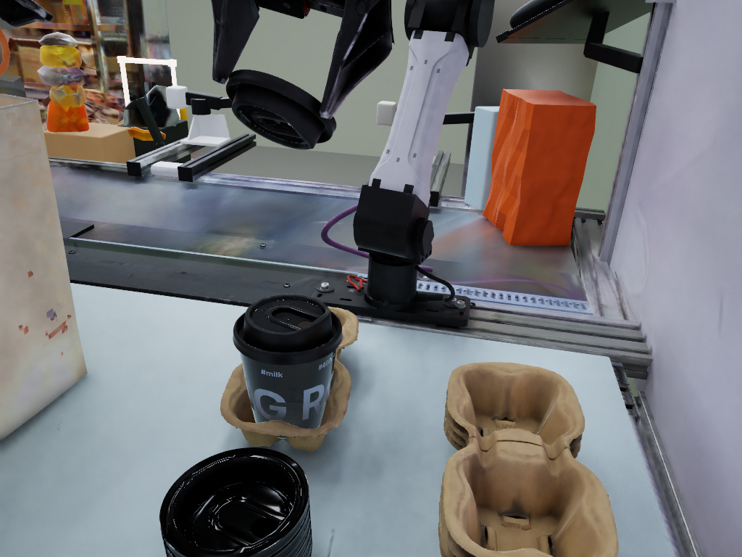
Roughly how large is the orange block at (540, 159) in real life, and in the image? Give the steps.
Physical size: about 25.7 cm
Opposite edges: (527, 245), (551, 90)
Size in the image = sqrt((551 - 527)^2 + (245 - 90)^2) = 157 px
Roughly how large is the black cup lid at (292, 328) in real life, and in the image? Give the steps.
Physical size: about 8.9 cm
Opposite edges: (233, 333), (342, 325)
Size in the image = sqrt((342 - 233)^2 + (333 - 325)^2) = 109 px
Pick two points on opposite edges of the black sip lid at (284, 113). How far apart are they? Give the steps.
Physical size: about 8.9 cm
Opposite edges: (227, 82), (330, 138)
Size in the image = sqrt((330 - 227)^2 + (138 - 82)^2) = 117 px
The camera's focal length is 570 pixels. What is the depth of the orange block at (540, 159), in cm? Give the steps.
Depth = focal length * physical size / size in the image = 570 * 25.7 / 157 = 93.3 cm
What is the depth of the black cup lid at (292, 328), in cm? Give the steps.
Depth = focal length * physical size / size in the image = 570 * 8.9 / 109 = 46.5 cm
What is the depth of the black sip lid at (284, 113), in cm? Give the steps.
Depth = focal length * physical size / size in the image = 570 * 8.9 / 117 = 43.4 cm
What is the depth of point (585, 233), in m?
1.051
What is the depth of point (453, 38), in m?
0.648
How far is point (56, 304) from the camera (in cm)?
51.6
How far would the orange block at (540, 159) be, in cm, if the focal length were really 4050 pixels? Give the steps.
Depth = focal length * physical size / size in the image = 4050 * 25.7 / 157 = 663.0 cm
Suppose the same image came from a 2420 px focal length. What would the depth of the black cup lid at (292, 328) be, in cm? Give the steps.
Depth = focal length * physical size / size in the image = 2420 * 8.9 / 109 = 197.6 cm
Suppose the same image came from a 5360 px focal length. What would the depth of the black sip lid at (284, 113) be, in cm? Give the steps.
Depth = focal length * physical size / size in the image = 5360 * 8.9 / 117 = 407.7 cm
